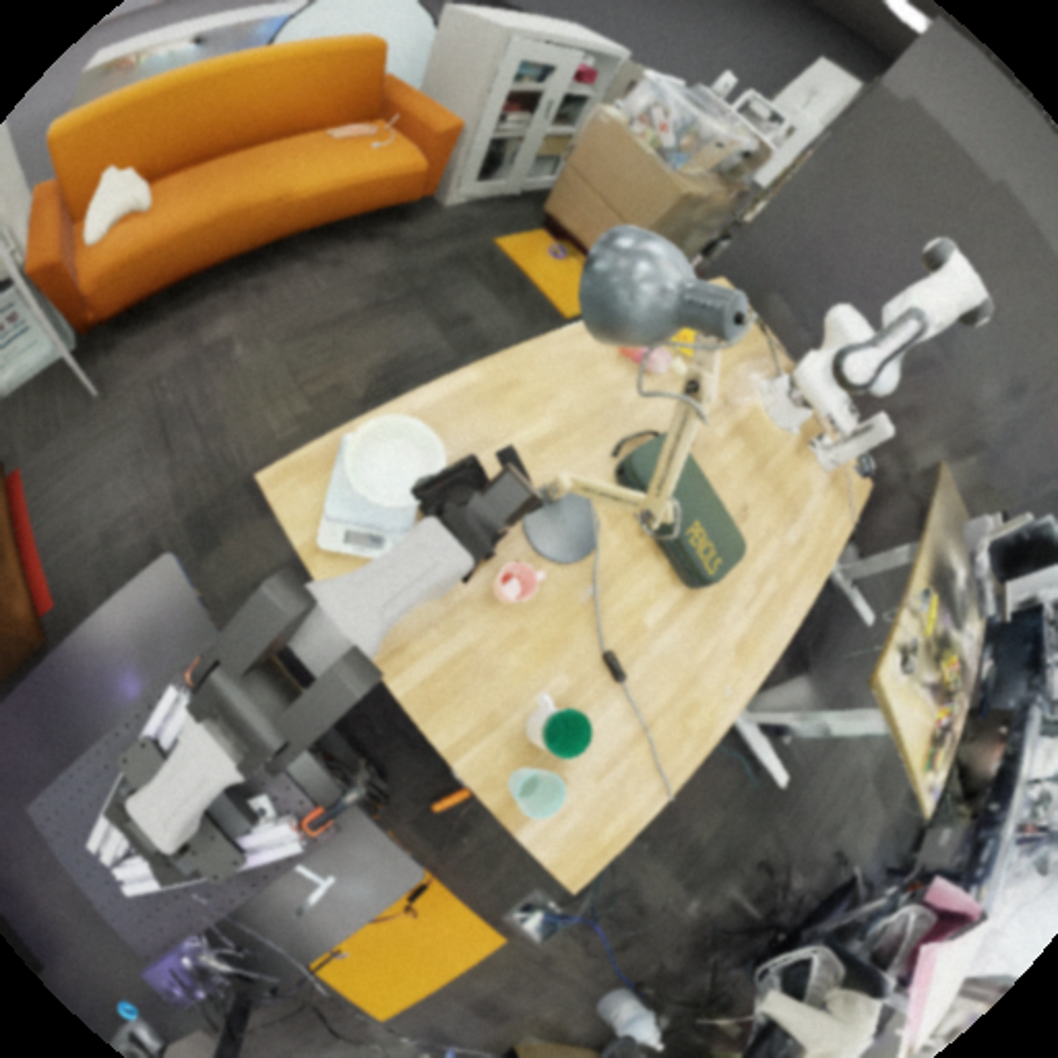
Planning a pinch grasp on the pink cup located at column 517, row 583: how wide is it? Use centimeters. 6.6
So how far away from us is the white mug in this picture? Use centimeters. 68.8
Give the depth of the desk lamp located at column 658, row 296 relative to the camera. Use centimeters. 41.5
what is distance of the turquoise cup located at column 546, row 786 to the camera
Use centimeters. 64.8
